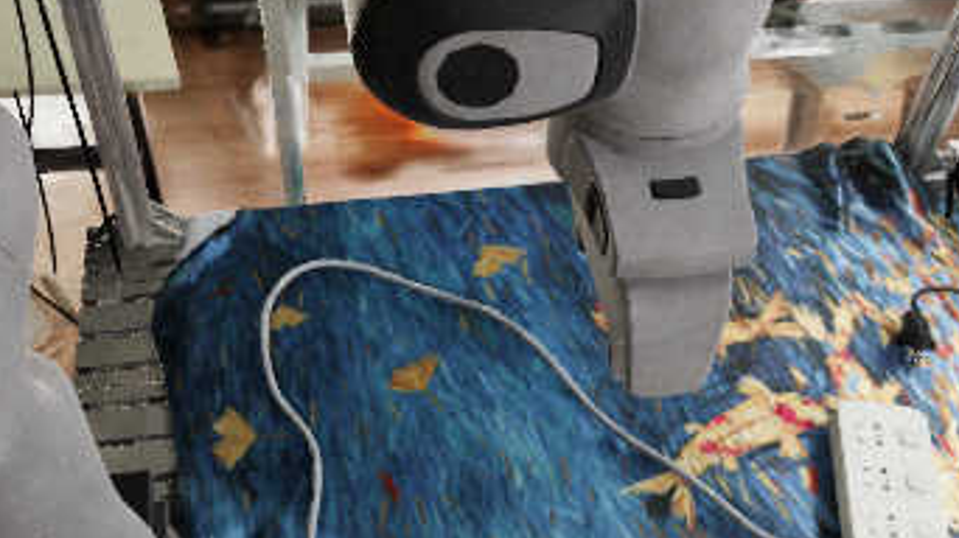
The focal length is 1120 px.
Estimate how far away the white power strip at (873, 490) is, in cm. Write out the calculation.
True span ≈ 8.0 cm
Edges: (836, 495), (939, 482)
Span in the image = sqrt((939 - 836)^2 + (495 - 482)^2) = 104 px
Distance = focal length * true span / span in the image = 1120 * 8.0 / 104 = 86.2 cm
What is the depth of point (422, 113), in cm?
44.9
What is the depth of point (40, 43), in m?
1.468
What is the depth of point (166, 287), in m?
1.055
